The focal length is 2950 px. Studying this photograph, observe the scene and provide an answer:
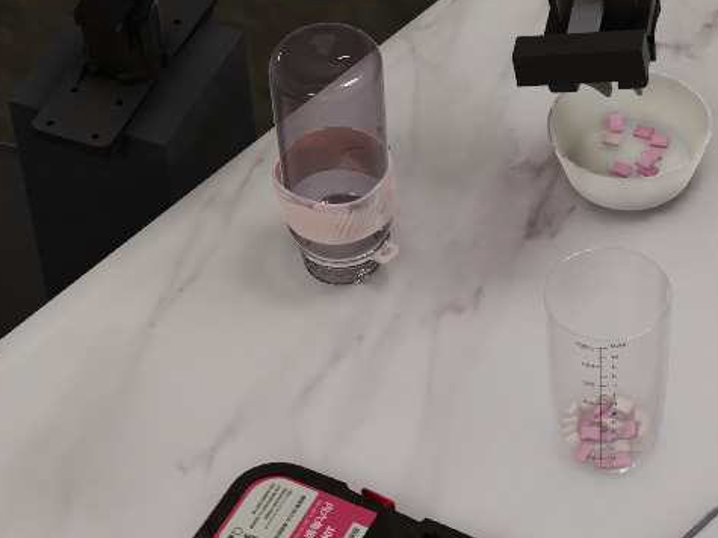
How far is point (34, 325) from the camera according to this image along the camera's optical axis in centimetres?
218.1

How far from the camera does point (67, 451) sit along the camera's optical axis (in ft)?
6.851

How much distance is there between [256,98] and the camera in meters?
3.345

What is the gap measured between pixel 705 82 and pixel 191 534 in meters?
0.575

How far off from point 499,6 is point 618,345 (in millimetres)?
525

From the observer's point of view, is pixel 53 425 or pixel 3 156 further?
pixel 3 156

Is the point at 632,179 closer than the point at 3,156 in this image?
Yes

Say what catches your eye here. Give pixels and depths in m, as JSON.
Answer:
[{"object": "bottle", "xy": [330, 144], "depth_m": 2.060}, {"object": "clear measuring cup", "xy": [584, 327], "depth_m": 2.031}]

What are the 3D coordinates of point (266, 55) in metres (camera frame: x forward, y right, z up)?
(3.394, -0.106, 0.246)

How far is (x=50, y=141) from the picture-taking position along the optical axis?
230.3cm

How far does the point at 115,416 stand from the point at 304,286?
0.586 ft

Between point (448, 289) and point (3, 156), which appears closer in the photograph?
point (448, 289)

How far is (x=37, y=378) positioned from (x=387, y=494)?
28.0 cm

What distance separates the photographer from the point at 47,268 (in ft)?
8.134

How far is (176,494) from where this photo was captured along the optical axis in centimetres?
205.5

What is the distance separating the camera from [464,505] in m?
2.034

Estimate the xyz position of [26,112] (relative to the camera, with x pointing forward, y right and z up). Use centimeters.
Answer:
(234.1, -26.3, 12.4)

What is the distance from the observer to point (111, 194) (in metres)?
2.368
